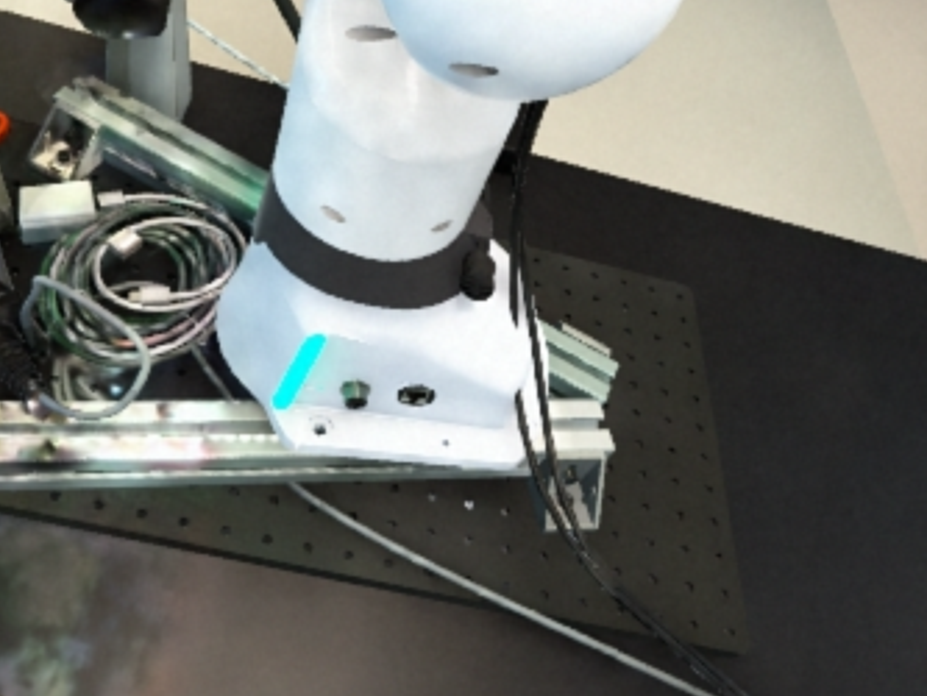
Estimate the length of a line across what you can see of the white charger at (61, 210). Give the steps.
Physical size ≈ 5.0 cm
Endpoints: (19, 216), (94, 207)
Apparent size = √((94 − 19)² + (216 − 207)²) = 76 px
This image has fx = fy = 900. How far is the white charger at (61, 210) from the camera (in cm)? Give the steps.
Depth = focal length × physical size / apparent size = 900 × 5.0 / 76 = 59.2 cm
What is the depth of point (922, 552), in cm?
66.7
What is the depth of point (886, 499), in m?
0.690
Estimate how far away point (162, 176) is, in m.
0.682
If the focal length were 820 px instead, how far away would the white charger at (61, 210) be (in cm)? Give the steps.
Depth = focal length × physical size / apparent size = 820 × 5.0 / 76 = 53.9 cm
